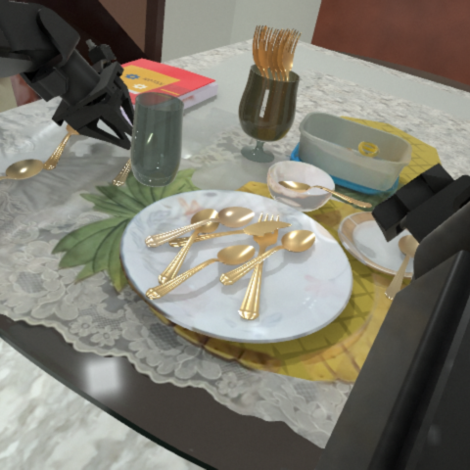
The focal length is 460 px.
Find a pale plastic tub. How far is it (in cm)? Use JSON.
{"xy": [335, 147], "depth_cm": 72.3}
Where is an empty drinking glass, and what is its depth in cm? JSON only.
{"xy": [153, 160], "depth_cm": 60.0}
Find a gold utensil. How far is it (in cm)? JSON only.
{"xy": [253, 295], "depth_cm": 48.1}
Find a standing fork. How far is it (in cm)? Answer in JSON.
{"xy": [263, 65], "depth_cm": 71.4}
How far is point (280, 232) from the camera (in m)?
0.598
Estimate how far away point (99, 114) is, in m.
0.598
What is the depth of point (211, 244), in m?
0.553
